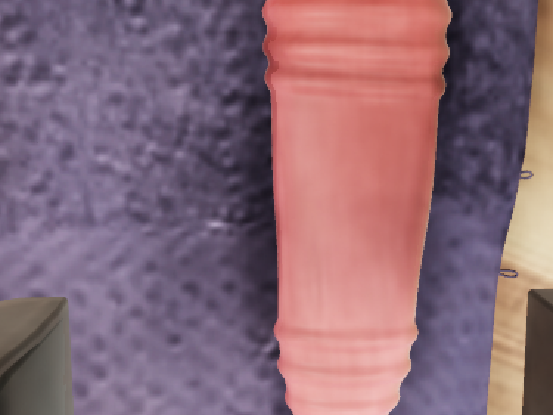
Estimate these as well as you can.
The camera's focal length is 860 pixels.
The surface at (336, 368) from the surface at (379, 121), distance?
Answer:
I'd say 3.2 centimeters.
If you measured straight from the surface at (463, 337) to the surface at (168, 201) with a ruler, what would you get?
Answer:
Straight line: 4.7 centimeters.
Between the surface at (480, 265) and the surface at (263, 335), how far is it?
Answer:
Straight line: 3.3 centimeters.
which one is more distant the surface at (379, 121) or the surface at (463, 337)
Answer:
The surface at (463, 337) is the farther one.
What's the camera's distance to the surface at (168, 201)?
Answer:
It's roughly 11.7 centimeters from the lens.
